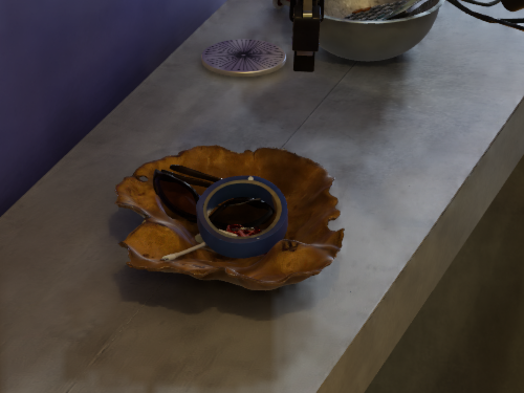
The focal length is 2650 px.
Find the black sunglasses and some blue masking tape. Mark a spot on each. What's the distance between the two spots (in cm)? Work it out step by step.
Black sunglasses: pixel (183, 195), depth ≈ 279.6 cm
Blue masking tape: pixel (277, 232), depth ≈ 274.5 cm
Difference in the image plane ≈ 10.7 cm
Depth difference = 279.6 − 274.5 = 5.1 cm
Straight-line distance = √(difference in the image plane² + depth difference²) = √(10.7² + 5.1²) = 11.9 cm
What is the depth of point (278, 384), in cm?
253.9
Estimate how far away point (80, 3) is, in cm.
304.2
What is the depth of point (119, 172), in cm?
296.2
